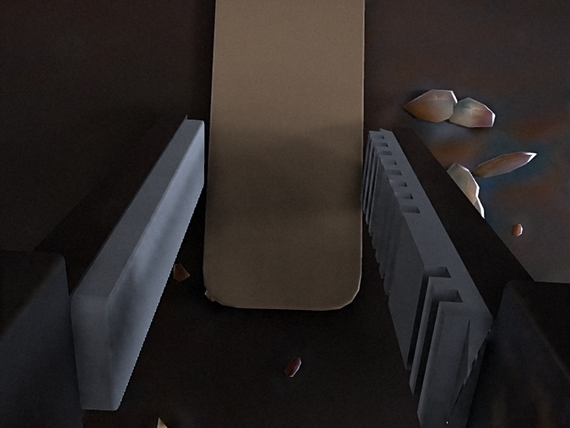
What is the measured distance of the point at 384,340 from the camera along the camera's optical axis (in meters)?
0.10

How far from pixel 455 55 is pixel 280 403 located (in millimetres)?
75

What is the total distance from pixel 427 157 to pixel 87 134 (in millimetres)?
64

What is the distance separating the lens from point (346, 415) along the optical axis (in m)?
0.10

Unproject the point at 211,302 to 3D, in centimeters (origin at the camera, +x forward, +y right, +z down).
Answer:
(10.2, -1.3, 1.5)

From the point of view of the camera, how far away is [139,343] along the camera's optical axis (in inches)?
2.26

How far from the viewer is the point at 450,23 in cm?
11.8

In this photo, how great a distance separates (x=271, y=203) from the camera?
9.9 centimetres

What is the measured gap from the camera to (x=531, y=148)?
0.366ft

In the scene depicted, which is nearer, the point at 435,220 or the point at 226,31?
the point at 435,220

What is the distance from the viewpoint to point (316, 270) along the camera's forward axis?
0.10 meters

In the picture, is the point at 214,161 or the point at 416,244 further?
the point at 214,161

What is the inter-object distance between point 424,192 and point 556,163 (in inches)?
2.11

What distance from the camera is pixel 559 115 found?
114 mm

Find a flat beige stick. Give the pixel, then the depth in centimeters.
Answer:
[279,255], 9.6 centimeters

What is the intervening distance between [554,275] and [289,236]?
0.161 feet

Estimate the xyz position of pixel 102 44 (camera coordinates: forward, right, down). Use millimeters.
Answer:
(114, -36, -33)
